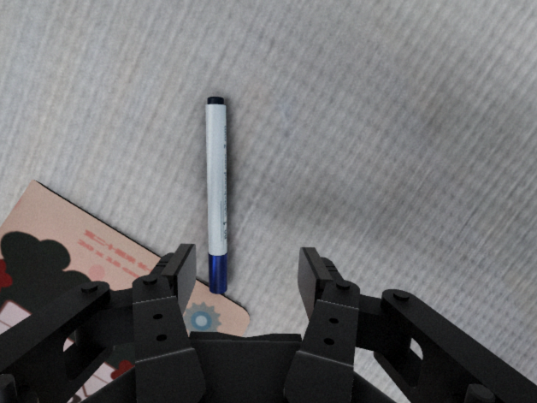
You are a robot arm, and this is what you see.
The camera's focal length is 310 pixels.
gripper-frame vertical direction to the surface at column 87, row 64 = up
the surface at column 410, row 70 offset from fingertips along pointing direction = 88 mm
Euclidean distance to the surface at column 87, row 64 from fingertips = 174 mm
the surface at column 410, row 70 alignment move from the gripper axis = right: 113 mm, up: 106 mm
